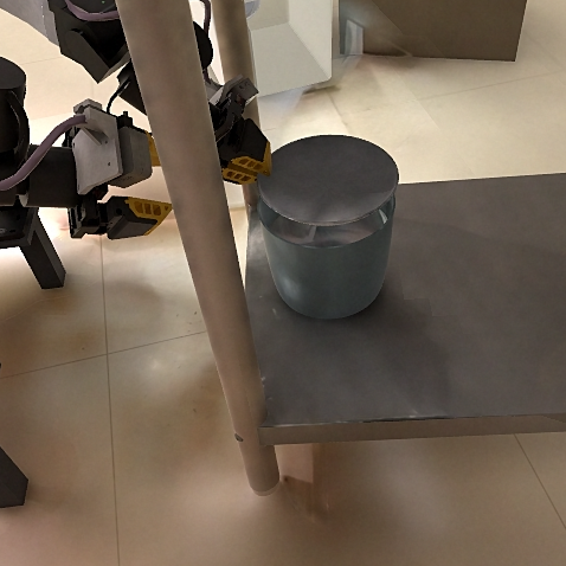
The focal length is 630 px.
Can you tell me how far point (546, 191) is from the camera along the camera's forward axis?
1.026 metres

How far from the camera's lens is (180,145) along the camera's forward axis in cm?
47.5

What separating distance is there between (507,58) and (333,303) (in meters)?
1.182

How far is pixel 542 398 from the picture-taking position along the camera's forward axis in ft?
2.473

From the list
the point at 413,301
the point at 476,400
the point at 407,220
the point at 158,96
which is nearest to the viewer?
the point at 158,96

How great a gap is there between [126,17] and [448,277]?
0.621 metres

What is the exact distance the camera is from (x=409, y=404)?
76.4 centimetres

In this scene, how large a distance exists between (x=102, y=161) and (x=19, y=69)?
0.095 metres

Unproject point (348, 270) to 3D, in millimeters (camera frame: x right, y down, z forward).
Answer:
(83, -15, 797)

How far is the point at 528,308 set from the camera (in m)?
0.856

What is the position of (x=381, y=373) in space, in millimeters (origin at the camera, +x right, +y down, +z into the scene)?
(127, 116, 801)

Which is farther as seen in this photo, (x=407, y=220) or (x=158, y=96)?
(x=407, y=220)

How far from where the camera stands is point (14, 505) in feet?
3.002

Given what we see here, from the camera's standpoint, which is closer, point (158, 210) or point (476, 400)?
point (158, 210)

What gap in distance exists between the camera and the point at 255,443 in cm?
78.3

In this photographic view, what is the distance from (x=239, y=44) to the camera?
34.23 inches

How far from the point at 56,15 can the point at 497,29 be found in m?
1.294
